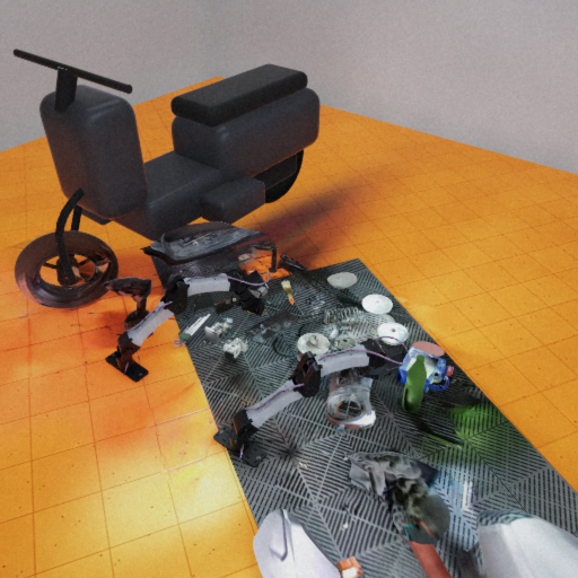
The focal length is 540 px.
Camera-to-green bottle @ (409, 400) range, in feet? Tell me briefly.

It's about 6.6 ft away.

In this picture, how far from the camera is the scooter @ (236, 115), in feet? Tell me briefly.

Depth: 8.4 ft.

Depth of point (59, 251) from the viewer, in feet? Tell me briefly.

That's 7.2 ft.

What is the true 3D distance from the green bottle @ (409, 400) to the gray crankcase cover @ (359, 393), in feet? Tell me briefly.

Around 0.6 ft.

